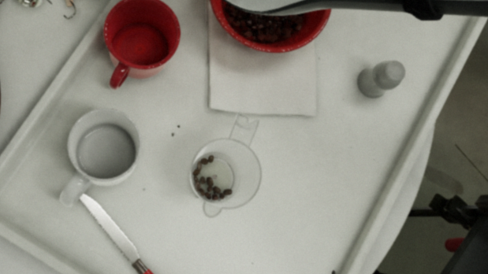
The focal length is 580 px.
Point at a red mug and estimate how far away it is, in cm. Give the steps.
Position in the image: (132, 49)
Endpoints: (105, 44), (180, 36)
Size in the image = sqrt((180 - 105)^2 + (44 - 36)^2) = 75 px
True size: about 8.9 cm
Depth = focal length * true size / size in the image = 580 * 8.9 / 75 = 68.8 cm
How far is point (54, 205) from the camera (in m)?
0.704
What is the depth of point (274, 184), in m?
0.745
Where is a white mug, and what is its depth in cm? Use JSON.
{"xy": [110, 154], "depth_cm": 72.1}
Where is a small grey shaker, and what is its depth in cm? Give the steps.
Position in the image: (381, 77)
Endpoints: (376, 65), (387, 91)
Size in the image = sqrt((387 - 376)^2 + (91 - 65)^2) = 28 px
True size: about 3.6 cm
Depth = focal length * true size / size in the image = 580 * 3.6 / 28 = 74.6 cm
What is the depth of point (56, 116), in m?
0.729
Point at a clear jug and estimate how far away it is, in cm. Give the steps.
Position in the image: (234, 150)
Endpoints: (190, 166), (260, 162)
Size in the image = sqrt((260 - 190)^2 + (166 - 162)^2) = 70 px
True size: about 8.0 cm
Depth = focal length * true size / size in the image = 580 * 8.0 / 70 = 66.3 cm
